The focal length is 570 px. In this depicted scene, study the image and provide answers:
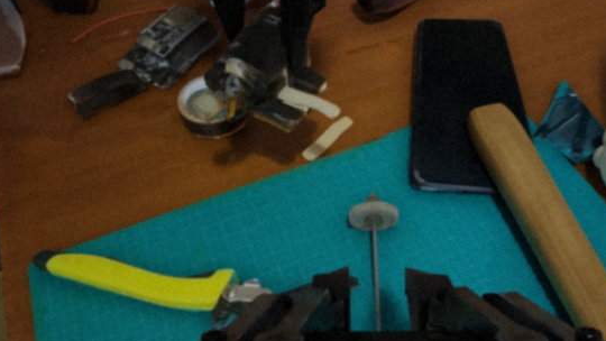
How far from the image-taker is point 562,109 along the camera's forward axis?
1.161 feet

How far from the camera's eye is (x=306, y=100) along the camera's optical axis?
0.284m

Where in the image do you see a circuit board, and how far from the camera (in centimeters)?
(158, 67), 40.0 centimeters

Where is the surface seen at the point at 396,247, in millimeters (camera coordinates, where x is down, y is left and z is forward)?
(41, -51, 303)

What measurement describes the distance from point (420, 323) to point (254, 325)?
6.1 centimetres

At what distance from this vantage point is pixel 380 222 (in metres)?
0.298

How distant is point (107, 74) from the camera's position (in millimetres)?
396

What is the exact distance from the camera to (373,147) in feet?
1.145

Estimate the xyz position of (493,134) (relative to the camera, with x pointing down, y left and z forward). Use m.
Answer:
(-0.021, -0.107, 0.311)

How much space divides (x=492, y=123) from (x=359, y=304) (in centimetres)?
12.7

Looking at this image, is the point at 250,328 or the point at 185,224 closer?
the point at 250,328

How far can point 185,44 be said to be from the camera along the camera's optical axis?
400mm

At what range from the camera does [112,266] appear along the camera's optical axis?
0.296 meters

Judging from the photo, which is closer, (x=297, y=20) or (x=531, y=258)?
(x=297, y=20)

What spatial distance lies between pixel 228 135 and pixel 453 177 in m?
0.143

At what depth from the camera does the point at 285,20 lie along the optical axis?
0.859ft

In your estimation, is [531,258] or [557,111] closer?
[531,258]

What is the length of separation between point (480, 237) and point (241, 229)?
13.1cm

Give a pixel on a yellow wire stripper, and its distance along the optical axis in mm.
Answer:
[90,267], 296 mm
